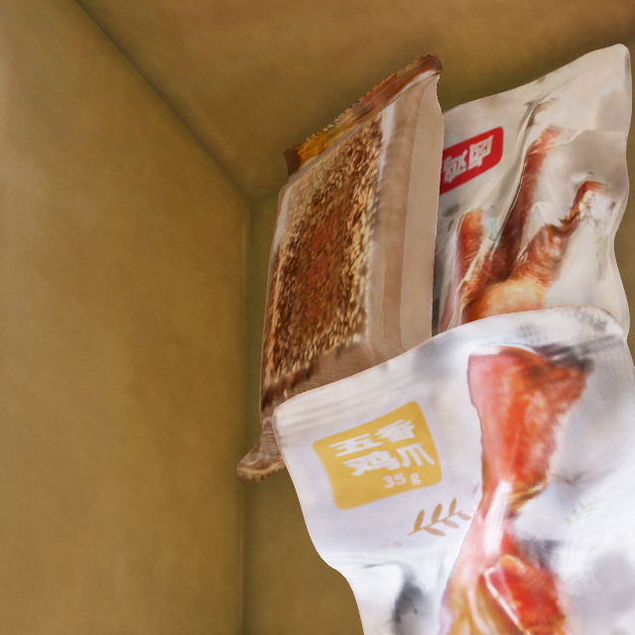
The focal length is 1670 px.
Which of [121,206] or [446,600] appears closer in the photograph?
[446,600]

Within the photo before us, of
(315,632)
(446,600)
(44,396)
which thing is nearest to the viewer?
(446,600)

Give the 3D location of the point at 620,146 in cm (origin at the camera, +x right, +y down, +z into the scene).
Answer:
(7.0, -3.9, 38.3)

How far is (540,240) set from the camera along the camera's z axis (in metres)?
0.372

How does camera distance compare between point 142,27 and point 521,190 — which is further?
point 142,27

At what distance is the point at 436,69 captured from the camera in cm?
41.1

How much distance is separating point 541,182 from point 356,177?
0.048 metres

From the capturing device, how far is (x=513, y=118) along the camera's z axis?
40.6 centimetres

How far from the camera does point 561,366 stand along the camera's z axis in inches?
12.92

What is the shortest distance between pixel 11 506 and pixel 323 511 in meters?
0.061

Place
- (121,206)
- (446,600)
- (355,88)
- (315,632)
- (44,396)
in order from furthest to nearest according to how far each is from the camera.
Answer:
(355,88) > (121,206) > (315,632) > (44,396) > (446,600)

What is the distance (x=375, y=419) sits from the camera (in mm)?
336

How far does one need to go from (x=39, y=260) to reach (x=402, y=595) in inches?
4.46

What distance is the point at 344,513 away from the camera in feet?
1.082

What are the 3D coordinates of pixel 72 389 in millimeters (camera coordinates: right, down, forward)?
(-53, 15, 360)

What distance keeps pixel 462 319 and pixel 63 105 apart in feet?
0.355

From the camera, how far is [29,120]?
0.380 meters

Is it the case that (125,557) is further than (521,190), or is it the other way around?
(521,190)

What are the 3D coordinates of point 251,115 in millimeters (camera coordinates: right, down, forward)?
(-17, -54, 443)

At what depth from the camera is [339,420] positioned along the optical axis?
336mm

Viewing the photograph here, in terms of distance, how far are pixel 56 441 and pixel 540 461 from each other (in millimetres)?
101

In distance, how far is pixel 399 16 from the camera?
1.369 feet

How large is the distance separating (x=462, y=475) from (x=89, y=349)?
9.3cm
